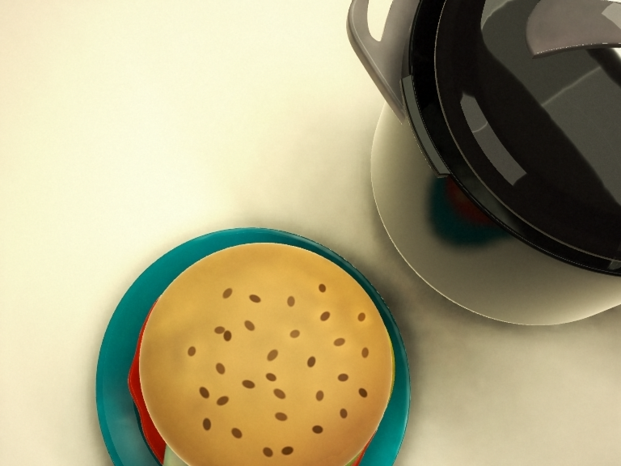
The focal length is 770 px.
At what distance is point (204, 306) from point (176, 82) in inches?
4.68

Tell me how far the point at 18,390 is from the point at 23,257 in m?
0.044

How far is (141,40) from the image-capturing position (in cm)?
29.0

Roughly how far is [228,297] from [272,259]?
0.053 ft

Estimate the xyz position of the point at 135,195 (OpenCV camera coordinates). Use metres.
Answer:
(-0.061, -0.013, 0.271)

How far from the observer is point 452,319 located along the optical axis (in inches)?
10.60

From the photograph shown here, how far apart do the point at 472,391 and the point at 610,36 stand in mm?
125

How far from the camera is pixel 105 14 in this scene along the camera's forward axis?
0.291m

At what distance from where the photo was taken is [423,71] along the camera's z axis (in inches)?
11.30

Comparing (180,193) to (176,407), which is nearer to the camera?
(176,407)

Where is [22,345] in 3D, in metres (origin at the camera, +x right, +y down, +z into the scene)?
(-0.094, 0.037, 0.251)

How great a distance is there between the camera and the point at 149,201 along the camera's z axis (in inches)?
10.65

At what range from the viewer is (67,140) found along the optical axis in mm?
274

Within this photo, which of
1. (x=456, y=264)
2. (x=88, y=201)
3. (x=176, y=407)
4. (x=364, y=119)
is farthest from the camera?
(x=364, y=119)

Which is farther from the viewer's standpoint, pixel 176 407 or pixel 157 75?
pixel 157 75

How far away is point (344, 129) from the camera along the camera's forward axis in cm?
28.7

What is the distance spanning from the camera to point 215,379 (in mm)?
188
